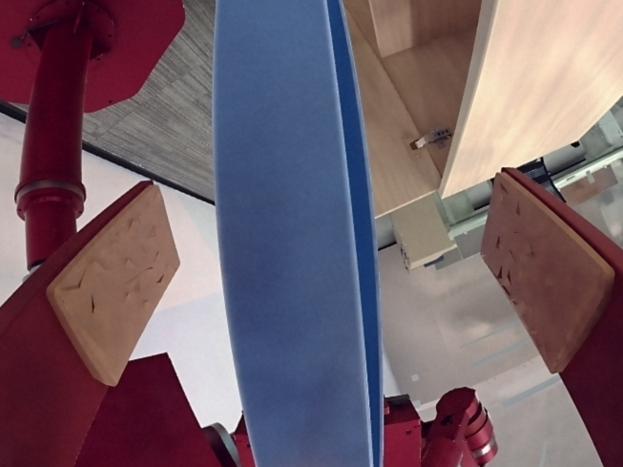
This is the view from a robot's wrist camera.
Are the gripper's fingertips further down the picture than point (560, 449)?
No.
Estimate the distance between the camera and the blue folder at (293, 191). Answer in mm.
84 millimeters.
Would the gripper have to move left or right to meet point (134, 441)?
Left.
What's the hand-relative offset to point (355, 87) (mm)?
8 millimeters to the right; 26 millimeters up; 30 millimeters forward.
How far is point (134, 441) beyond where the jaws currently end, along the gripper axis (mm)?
75 millimeters.
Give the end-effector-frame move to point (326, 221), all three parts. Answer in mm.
0 millimeters to the left; 5 millimeters down; 9 millimeters forward.
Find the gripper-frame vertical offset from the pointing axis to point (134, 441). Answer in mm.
365 millimeters down.
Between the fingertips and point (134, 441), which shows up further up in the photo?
The fingertips.
